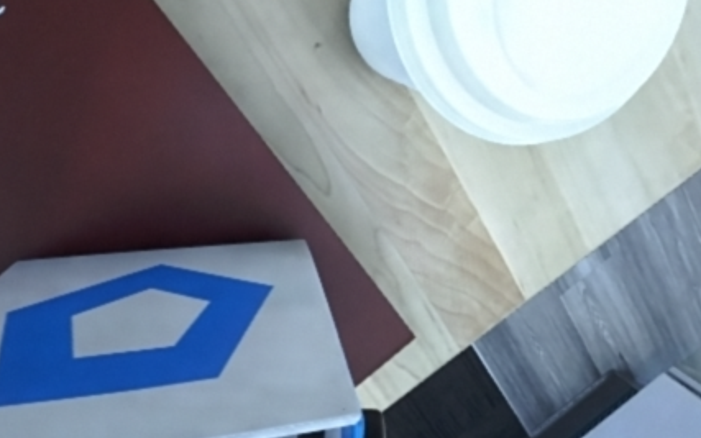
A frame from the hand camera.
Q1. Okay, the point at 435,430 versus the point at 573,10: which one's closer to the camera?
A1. point at 573,10

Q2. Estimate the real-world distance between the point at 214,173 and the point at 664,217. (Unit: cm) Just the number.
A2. 156.3

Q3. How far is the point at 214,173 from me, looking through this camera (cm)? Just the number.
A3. 16.8

